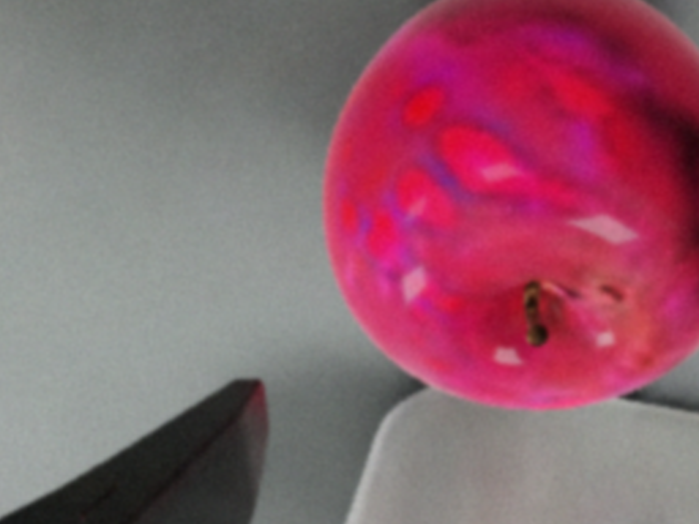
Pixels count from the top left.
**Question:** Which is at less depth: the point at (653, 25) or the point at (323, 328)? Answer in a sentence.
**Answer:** The point at (653, 25) is nearer.

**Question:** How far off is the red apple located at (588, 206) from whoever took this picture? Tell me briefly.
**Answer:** 175 millimeters from the camera.

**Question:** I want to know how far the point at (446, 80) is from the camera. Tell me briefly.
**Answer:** Somewhere near 182 millimeters.

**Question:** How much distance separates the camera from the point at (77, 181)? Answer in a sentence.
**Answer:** I'd say 281 millimeters.

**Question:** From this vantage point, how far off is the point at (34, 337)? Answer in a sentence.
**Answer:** The camera is 328 millimeters from the point at (34, 337).

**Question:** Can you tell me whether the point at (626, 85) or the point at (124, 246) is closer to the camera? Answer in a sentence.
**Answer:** It's the point at (626, 85).

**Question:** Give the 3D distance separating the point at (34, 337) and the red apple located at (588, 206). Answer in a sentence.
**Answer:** The distance is about 200 millimeters.

